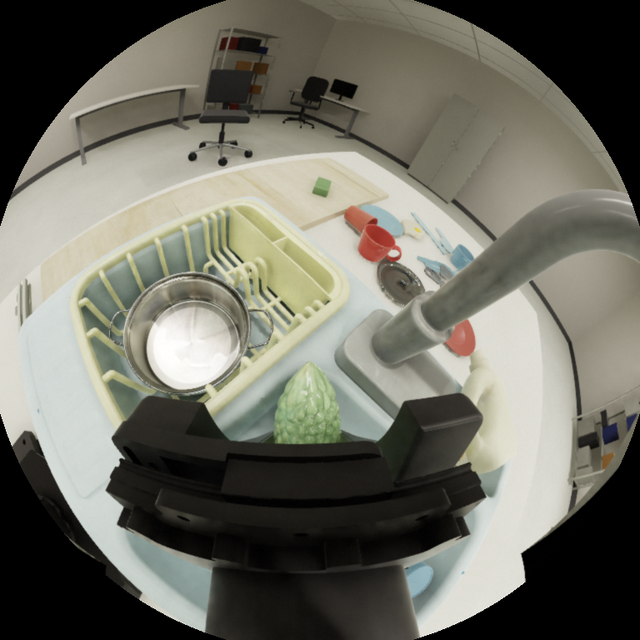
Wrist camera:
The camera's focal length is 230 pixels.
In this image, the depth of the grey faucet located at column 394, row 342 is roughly 0.114 metres.
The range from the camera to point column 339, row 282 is 0.168 metres.
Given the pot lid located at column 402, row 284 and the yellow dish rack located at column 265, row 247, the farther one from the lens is the pot lid.
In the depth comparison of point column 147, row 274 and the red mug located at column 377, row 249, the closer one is point column 147, row 274.
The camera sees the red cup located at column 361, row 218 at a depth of 0.370 metres.
